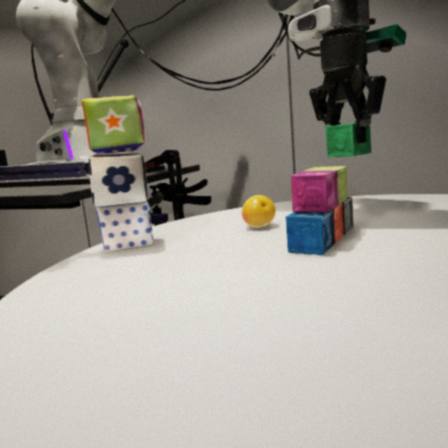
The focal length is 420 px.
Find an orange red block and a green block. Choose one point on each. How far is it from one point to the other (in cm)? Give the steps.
Orange red block: pixel (338, 227), depth ≈ 65.0 cm
Green block: pixel (335, 133), depth ≈ 72.3 cm
Gap across the image ≈ 15.9 cm
Depth gap = 72.3 - 65.0 = 7.3 cm
Straight-line distance = sqrt(gap across the image^2 + depth gap^2) = sqrt(15.9^2 + 7.3^2) = 17.5 cm
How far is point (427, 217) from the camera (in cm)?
75.9
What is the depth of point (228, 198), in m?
2.073
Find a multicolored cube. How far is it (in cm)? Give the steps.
Pixel: (115, 130)
Opposite edges: (86, 127), (143, 121)
Span in the image = sqrt((143 - 86)^2 + (127 - 121)^2) = 57 px
True span ≈ 8.4 cm
Distance = focal length * true span / span in the image = 420 * 8.4 / 57 = 61.9 cm
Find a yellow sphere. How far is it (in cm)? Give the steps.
Pixel: (253, 215)
Opposite edges: (241, 211), (275, 211)
Span in the image = 275 - 241 = 34 px
True span ≈ 6.0 cm
Distance = focal length * true span / span in the image = 420 * 6.0 / 34 = 74.1 cm
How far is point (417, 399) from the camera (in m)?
0.272
